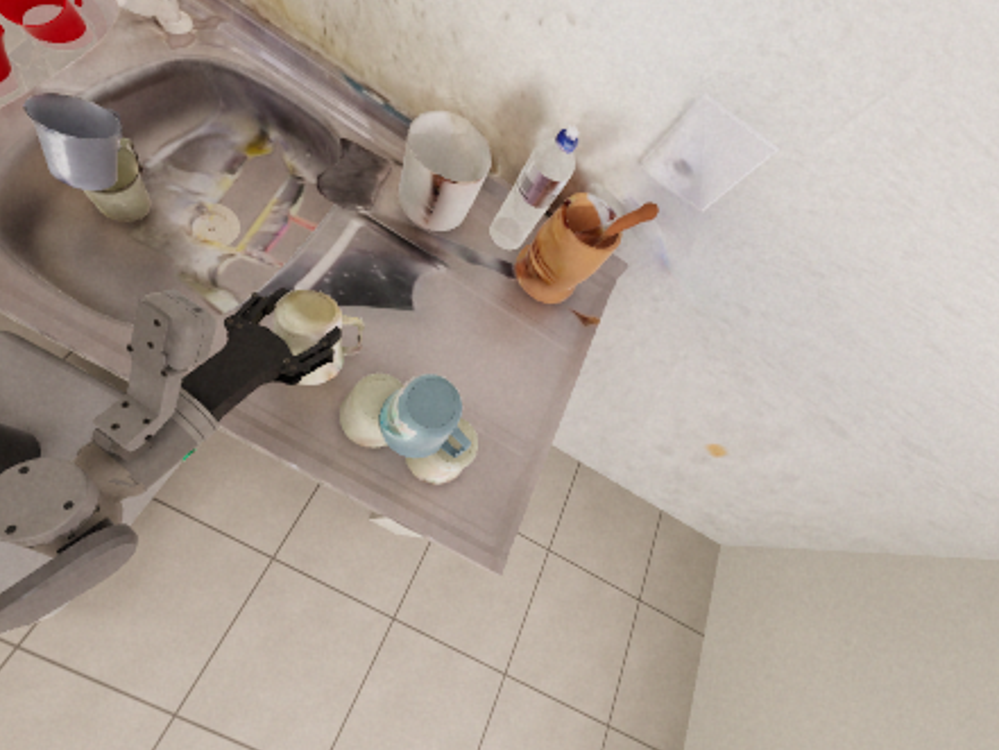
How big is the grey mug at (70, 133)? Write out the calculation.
Real size ~ 10.9 cm
Edge pixels: (65, 183), (74, 97)
Apparent size = sqrt((74 - 65)**2 + (183 - 97)**2) = 86 px
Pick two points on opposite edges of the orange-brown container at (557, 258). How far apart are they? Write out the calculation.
Real size ~ 18.0 cm
Edge pixels: (525, 290), (610, 206)
Apparent size = sqrt((610 - 525)**2 + (290 - 206)**2) = 120 px
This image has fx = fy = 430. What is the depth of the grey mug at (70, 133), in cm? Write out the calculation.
Distance from the camera = focal length * real size / apparent size = 430 * 10.9 / 86 = 54.5 cm
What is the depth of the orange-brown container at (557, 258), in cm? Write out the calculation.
Distance from the camera = focal length * real size / apparent size = 430 * 18.0 / 120 = 64.5 cm
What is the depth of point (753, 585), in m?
1.549
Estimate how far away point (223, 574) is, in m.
1.199
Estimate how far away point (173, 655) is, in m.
1.113
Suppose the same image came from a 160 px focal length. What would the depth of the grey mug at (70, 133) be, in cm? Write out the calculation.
Distance from the camera = focal length * real size / apparent size = 160 * 10.9 / 86 = 20.3 cm
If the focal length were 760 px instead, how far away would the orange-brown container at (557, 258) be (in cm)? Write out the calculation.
Distance from the camera = focal length * real size / apparent size = 760 * 18.0 / 120 = 114.0 cm
